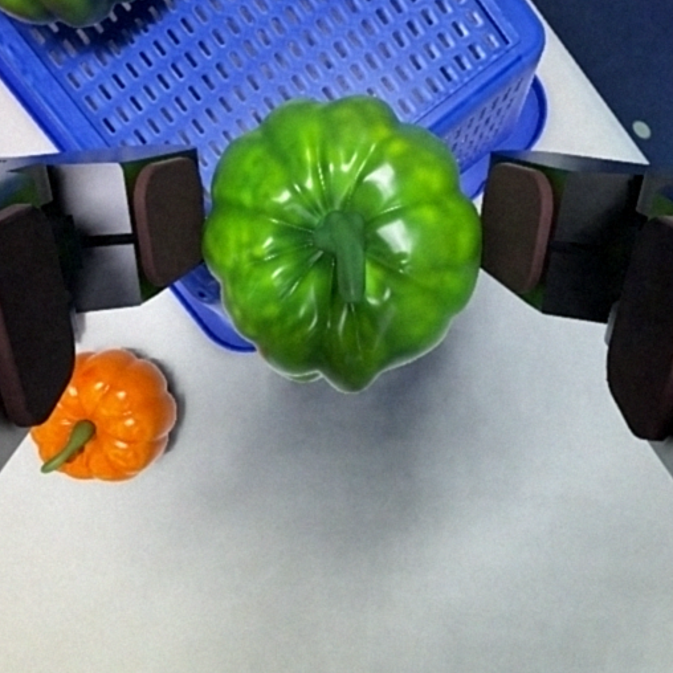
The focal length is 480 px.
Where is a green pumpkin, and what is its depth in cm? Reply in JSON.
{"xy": [387, 258], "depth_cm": 12.1}
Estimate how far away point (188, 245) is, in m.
0.13
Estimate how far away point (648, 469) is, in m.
0.33
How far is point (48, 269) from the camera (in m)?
0.07
